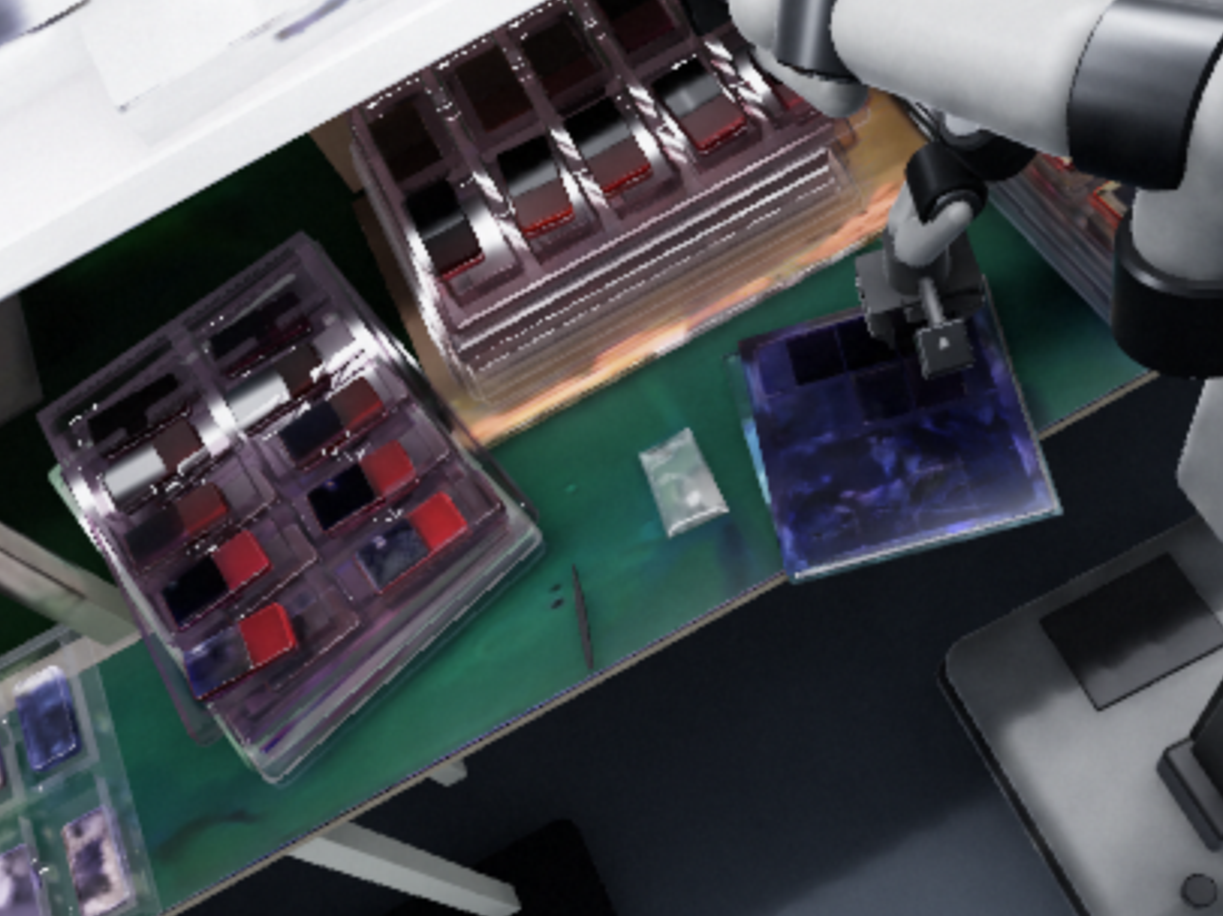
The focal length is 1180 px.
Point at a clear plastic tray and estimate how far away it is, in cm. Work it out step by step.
Position in the image: (344, 323)
Edges: (117, 583), (409, 381)
Size in the image = √((409 - 117)² + (583 - 381)²) = 355 px
Real size ≈ 33.7 cm
Depth = focal length × real size / size in the image = 1180 × 33.7 / 355 = 112.0 cm
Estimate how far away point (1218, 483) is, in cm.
89.8
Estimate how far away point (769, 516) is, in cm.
112.2
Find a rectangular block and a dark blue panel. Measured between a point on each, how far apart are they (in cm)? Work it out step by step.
Rectangular block: at (314, 429), depth ≈ 114.2 cm
Dark blue panel: at (844, 507), depth ≈ 109.3 cm
Difference across the image ≈ 51.5 cm
Depth difference = 114.2 - 109.3 = 4.9 cm
Distance = √(difference across the image² + depth difference²) = √(51.5² + 4.9²) = 51.7 cm
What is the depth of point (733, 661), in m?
1.883
